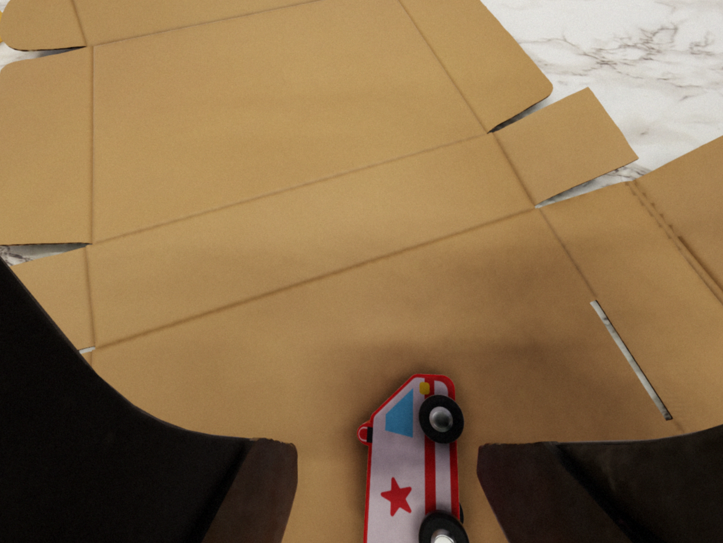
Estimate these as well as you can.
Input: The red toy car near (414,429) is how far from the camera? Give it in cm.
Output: 10.8
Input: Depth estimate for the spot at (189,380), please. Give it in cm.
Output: 13.6
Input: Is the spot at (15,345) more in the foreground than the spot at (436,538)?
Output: Yep.
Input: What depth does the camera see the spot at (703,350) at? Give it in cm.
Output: 13.8
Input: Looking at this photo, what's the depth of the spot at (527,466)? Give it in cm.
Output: 6.6
